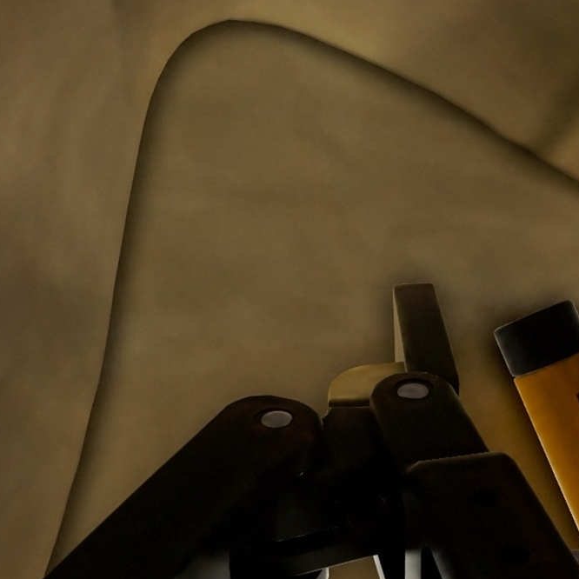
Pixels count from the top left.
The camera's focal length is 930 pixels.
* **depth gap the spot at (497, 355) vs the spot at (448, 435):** 7 centimetres.
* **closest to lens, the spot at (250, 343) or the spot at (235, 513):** The spot at (235, 513).
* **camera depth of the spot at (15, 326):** 13 centimetres.
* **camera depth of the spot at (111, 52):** 14 centimetres.
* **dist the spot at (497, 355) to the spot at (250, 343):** 5 centimetres.
